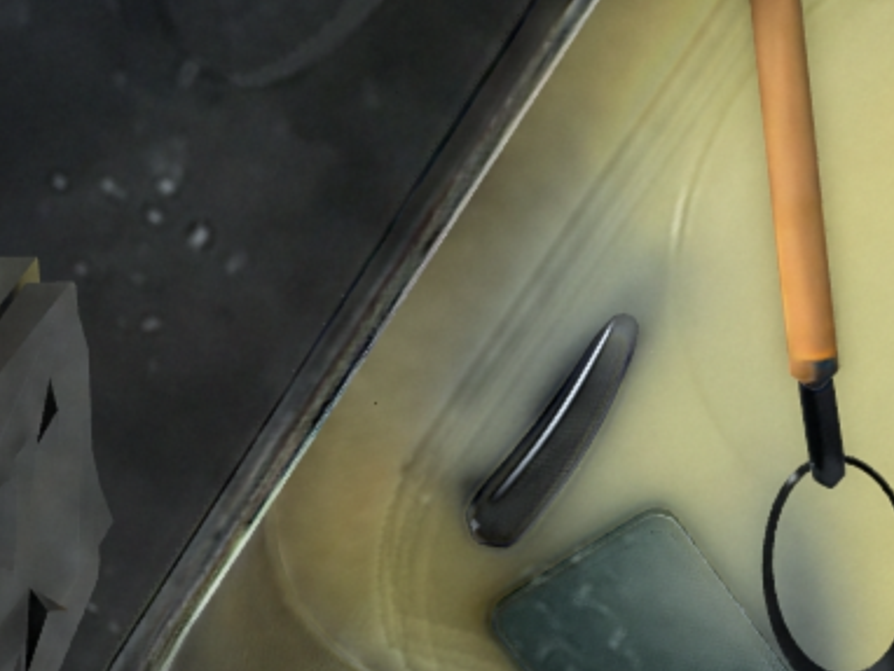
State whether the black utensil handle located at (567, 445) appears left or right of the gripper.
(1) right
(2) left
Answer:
(1)
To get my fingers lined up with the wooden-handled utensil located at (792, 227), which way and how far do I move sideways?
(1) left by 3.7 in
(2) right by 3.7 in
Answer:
(2)
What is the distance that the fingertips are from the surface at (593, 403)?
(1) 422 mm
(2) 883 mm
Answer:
(1)
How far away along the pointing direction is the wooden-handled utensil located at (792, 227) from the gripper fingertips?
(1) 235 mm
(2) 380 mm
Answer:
(2)
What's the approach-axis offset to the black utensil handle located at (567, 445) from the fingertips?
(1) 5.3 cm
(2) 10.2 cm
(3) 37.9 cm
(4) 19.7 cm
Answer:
(3)
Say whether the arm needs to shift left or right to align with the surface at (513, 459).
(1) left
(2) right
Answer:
(2)
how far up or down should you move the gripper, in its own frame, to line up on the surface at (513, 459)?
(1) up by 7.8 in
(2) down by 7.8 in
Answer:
(2)
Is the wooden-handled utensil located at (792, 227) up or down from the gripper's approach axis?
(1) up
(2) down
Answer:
(2)
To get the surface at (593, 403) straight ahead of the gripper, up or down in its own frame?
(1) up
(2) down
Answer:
(2)
